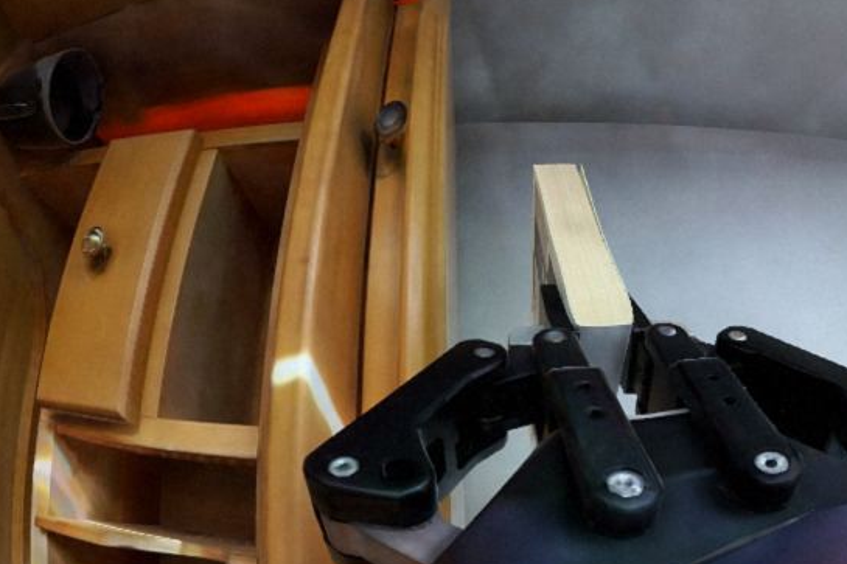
sideways move to the black cup - 38.6 centimetres to the left.
gripper-frame up/down to the small drawer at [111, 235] - 0.2 centimetres up.
shift to point the gripper at the point at [177, 171] - 23.6 centimetres to the left / 3.5 centimetres up.
wrist image vertical delta from the gripper axis to the black cup - 10.6 centimetres up.
the small drawer lateral offset from jaws - 27.5 centimetres to the left.
